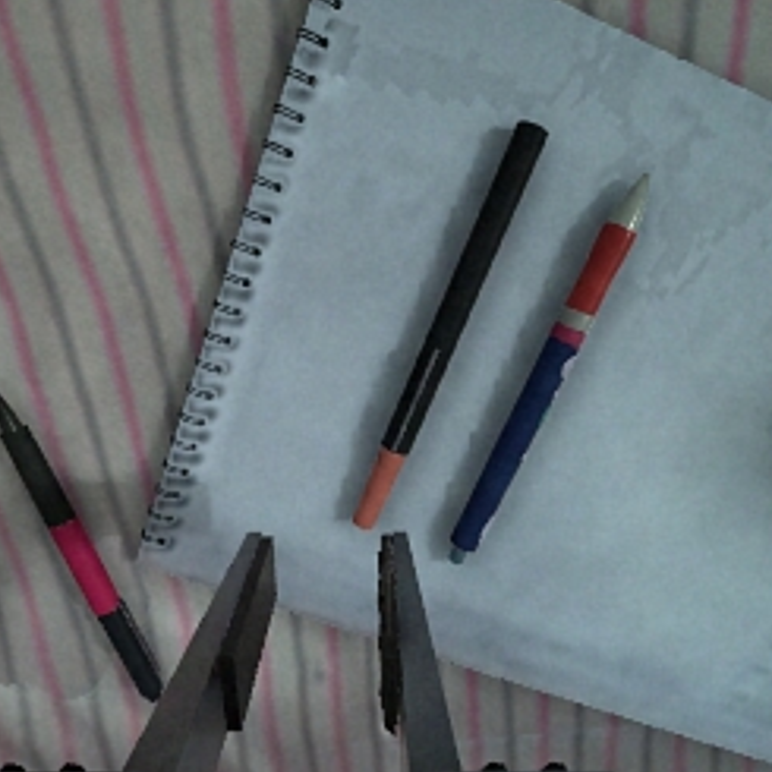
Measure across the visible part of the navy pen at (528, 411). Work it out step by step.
Actual span ≈ 13.6 cm
Edge pixels: (453, 563), (648, 173)
Span in the image = √((648 - 453)² + (563 - 173)²) = 436 px
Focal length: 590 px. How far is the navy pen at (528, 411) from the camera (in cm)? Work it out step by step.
Depth = focal length · actual span / span in the image = 590 · 13.6 / 436 = 18.4 cm
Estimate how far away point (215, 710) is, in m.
0.11
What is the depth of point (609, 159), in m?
0.17
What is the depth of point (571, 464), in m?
0.21
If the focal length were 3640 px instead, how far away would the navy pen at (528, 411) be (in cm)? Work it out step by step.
Depth = focal length · actual span / span in the image = 3640 · 13.6 / 436 = 113.5 cm
